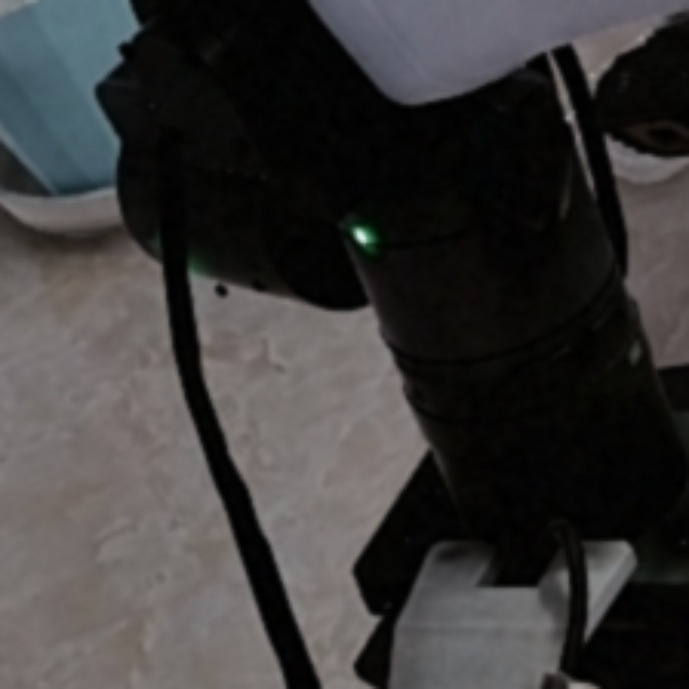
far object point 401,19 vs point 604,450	point 604,450
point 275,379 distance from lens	39.8 in
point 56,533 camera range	39.3 in
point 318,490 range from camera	37.3 in
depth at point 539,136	21.5 in
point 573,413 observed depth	23.0 in
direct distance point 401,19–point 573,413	5.0 in
